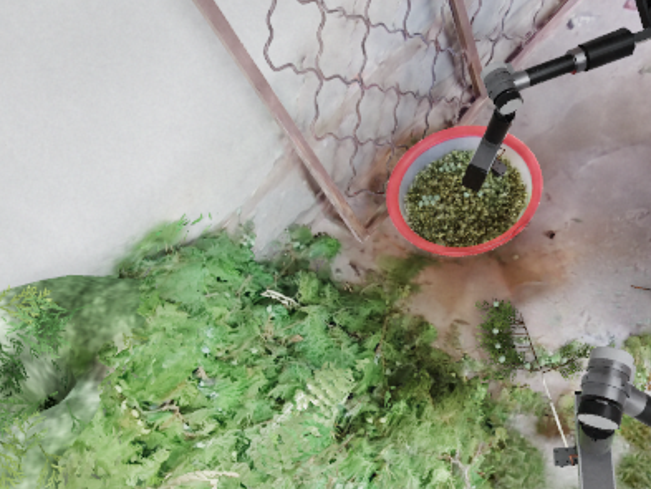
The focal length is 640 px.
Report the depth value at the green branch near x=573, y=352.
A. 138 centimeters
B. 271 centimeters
A
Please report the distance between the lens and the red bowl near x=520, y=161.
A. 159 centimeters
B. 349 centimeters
A
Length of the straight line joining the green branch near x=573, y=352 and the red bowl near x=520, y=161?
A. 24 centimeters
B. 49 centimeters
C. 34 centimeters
B
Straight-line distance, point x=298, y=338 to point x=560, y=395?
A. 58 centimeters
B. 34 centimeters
A
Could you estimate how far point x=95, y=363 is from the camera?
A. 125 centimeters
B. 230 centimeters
A
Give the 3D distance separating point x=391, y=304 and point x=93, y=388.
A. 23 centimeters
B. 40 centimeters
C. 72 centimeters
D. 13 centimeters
C
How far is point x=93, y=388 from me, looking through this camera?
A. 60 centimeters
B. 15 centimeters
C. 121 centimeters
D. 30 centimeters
C
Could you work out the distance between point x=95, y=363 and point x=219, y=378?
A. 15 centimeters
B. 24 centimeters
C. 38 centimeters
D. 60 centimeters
B
